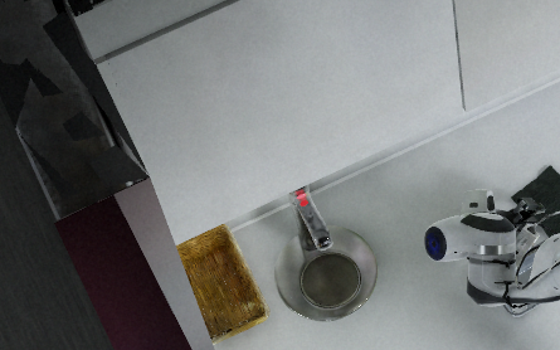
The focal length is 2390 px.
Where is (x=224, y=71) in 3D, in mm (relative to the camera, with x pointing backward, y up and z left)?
(-4002, 174, 93)

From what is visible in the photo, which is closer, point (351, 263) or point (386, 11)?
point (386, 11)

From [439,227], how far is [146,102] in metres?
0.995

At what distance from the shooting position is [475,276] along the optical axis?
477.2 centimetres

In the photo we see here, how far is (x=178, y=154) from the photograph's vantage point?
4.172m

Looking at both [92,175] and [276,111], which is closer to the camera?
[276,111]

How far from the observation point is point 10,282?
20.253ft

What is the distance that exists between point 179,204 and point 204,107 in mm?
310

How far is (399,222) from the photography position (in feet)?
16.833

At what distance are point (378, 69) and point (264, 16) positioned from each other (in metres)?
0.381

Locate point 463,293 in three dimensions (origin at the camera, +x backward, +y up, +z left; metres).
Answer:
(-5.041, -0.251, -0.388)

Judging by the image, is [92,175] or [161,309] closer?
[161,309]

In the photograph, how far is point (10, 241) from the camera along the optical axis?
6225 mm

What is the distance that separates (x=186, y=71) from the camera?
12.956 feet

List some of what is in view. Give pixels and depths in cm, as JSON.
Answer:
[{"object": "round metal disc", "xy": [334, 280], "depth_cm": 507.9}]

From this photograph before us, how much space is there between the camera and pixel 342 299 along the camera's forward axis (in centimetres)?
505.9

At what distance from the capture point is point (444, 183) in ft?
16.925

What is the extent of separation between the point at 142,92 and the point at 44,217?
2.343 m
